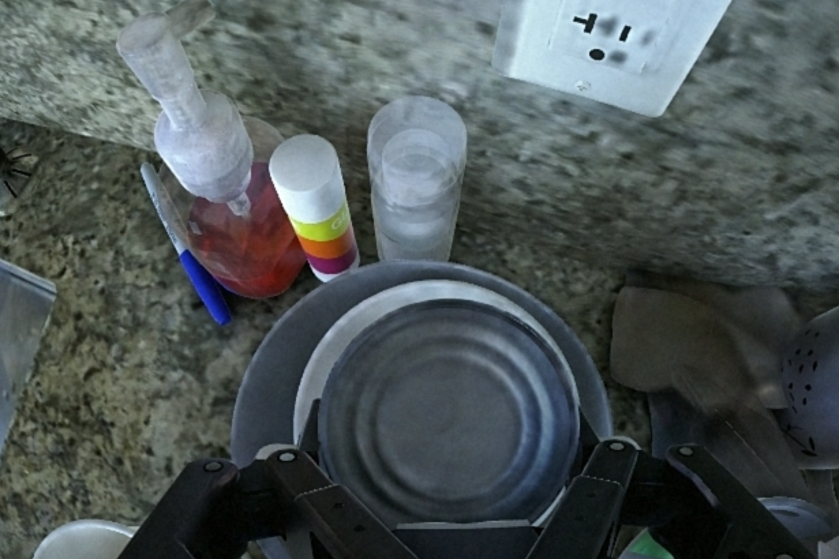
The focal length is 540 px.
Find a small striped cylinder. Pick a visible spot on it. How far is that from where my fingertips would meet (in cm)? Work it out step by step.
Where the fingertips would meet: at (443, 415), depth ≈ 18.3 cm
Small striped cylinder: at (333, 254), depth ≈ 27.9 cm
Ahead = object depth − fingertip depth = 27.9 − 18.3 = 9.6 cm
Right of the fingertips ≈ -5.1 cm
Down from the fingertips ≈ -5.4 cm
Total distance = √(ahead² + right² + down²) = √(9.6² + (-5.1)² + (-5.4)²) = 12.1 cm
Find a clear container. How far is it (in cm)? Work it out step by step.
Pixel: (415, 201)
Edge pixels: (369, 178), (462, 178)
Span in pixels = 462 − 369 = 93 px
Physical span ≈ 3.9 cm
Distance = focal length × physical span ÷ span in pixels = 540 × 3.9 ÷ 93 = 22.6 cm
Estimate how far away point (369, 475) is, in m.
0.14
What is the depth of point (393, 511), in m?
0.14
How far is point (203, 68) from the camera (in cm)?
24.8
